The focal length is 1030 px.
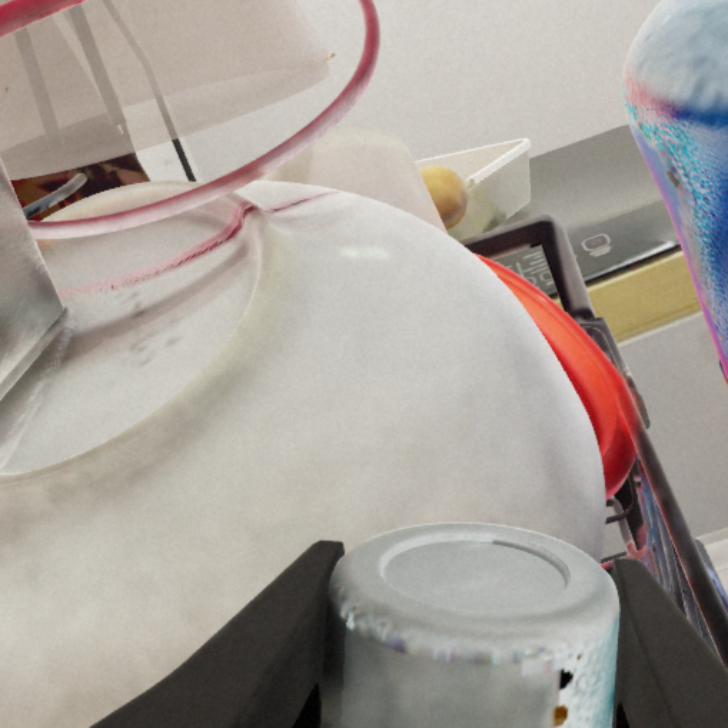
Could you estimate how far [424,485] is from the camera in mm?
185

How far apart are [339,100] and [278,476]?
0.084m

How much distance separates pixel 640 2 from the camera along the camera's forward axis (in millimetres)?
1514

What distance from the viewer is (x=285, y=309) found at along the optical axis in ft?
0.636

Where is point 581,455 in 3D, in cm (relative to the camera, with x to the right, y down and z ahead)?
(4.7, 2.0, 22.1)

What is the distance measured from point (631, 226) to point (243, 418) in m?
0.811

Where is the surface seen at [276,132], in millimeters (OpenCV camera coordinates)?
(-135, -366, 1628)

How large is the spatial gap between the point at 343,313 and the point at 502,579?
0.314 ft

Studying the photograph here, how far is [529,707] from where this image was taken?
9.4cm

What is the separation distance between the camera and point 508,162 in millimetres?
1036

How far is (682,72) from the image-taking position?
0.177m

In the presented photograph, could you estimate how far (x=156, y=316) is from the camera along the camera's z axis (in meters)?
0.211

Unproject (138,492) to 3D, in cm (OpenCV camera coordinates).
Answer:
(-3.6, 2.0, 17.7)

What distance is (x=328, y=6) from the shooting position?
61.11 inches

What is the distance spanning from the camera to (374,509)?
7.11 inches
